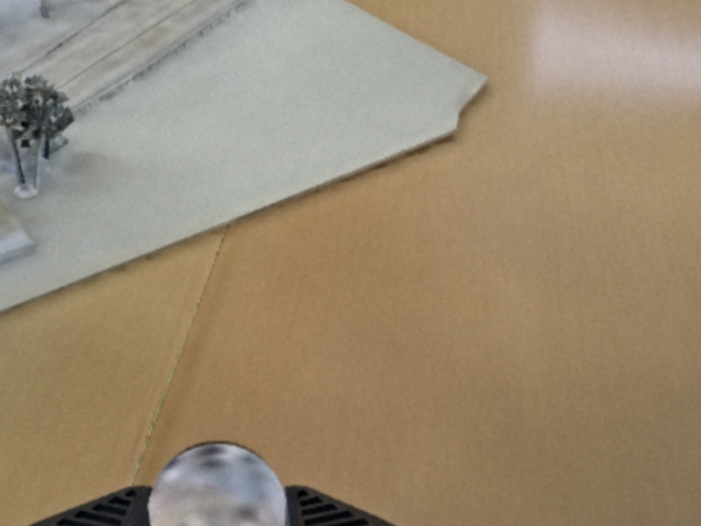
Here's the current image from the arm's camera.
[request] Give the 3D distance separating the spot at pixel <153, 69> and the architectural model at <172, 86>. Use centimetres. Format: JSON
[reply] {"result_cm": 2.9}
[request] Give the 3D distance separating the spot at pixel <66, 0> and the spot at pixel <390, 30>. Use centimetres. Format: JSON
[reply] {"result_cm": 25.2}
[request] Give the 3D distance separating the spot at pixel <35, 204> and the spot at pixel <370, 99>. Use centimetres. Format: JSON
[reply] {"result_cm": 23.6}
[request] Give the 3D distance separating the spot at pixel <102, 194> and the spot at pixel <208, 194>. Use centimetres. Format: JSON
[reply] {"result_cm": 6.2}
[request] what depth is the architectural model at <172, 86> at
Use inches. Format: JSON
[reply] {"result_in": 25.8}
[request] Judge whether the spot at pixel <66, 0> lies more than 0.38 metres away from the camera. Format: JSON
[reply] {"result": true}
